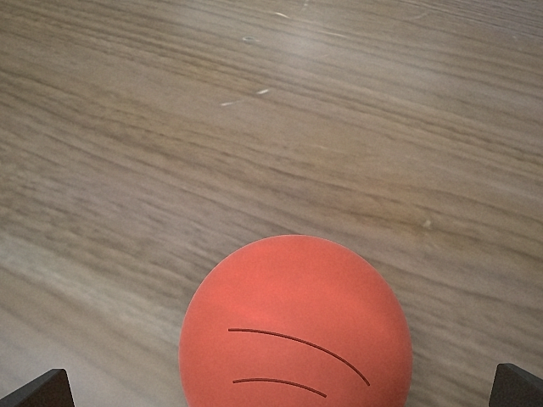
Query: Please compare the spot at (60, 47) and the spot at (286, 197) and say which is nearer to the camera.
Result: Between the spot at (60, 47) and the spot at (286, 197), the lens is nearest to the spot at (286, 197).
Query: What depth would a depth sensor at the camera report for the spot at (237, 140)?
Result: From the look of it, the spot at (237, 140) is 19.1 centimeters from the camera.
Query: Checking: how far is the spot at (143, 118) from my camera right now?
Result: The spot at (143, 118) is at a depth of 19.7 centimeters.
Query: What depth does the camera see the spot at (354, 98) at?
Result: The distance from the camera to the spot at (354, 98) is 20.2 centimeters.
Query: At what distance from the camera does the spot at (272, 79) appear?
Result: In this image, the depth of the spot at (272, 79) is roughly 20.8 centimeters.
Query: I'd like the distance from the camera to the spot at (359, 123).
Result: Seen from the camera, the spot at (359, 123) lies at a depth of 19.6 centimeters.
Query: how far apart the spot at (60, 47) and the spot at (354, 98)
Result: The spot at (60, 47) and the spot at (354, 98) sit about 14.7 centimeters from each other.
